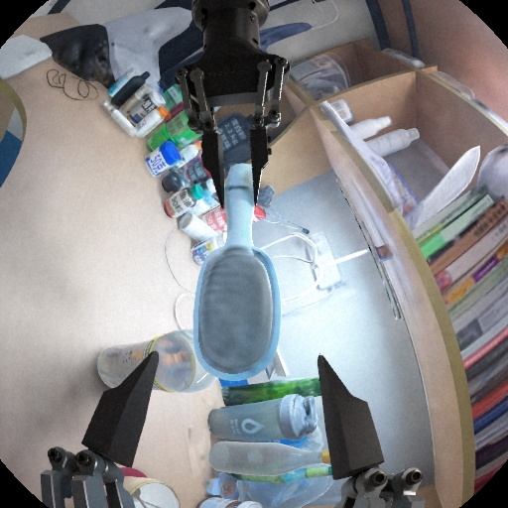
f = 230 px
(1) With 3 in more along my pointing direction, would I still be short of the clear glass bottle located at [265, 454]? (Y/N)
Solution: N
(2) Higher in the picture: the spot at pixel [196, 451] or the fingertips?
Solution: the fingertips
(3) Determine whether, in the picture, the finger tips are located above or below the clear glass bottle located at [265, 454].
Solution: above
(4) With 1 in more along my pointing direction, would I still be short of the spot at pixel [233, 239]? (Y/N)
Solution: Y
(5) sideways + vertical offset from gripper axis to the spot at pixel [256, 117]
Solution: 0.4 in right; 4.6 in up
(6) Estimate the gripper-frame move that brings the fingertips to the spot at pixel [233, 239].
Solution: 0.2 in left; 1.3 in up; 2.6 in forward
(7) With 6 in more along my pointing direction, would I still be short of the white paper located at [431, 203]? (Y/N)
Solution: Y
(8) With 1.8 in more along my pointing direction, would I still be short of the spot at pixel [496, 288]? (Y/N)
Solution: Y
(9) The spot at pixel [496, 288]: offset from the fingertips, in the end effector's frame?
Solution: 15.5 in right; 1.8 in down; 3.5 in forward
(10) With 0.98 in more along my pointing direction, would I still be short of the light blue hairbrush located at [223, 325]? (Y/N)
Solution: N
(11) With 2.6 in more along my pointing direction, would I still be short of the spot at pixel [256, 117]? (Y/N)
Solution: Y
